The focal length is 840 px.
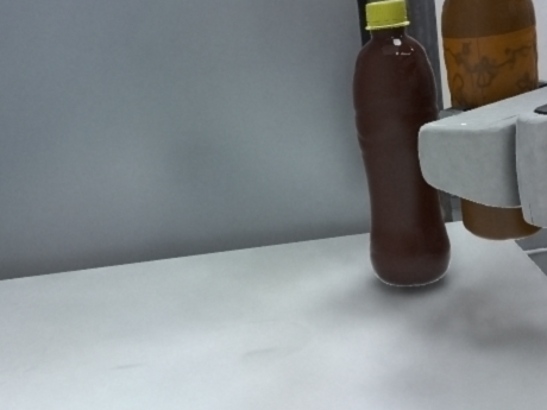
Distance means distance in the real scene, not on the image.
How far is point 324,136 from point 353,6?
12.5cm

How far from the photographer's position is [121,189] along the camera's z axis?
835mm

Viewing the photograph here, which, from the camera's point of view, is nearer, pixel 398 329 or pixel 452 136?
pixel 452 136

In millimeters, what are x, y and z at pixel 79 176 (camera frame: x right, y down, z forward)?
(-194, -28, 832)

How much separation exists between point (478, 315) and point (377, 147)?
0.143 meters

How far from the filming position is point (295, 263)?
76.2 cm

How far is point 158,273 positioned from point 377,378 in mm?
309

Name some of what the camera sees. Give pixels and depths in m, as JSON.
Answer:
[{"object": "dark red drink bottle", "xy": [381, 109], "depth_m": 0.625}]

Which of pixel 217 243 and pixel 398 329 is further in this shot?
pixel 217 243

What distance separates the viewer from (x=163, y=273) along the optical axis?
2.566ft

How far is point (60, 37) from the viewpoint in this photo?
79.4 cm

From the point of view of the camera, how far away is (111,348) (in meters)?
0.632

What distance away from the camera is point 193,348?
612 mm

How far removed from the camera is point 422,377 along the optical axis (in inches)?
20.73

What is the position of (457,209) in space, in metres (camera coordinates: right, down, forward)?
(0.291, 0.008, 1.342)

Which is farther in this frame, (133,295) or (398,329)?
(133,295)

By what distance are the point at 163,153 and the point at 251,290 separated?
190 mm

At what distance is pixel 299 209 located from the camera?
0.839 m
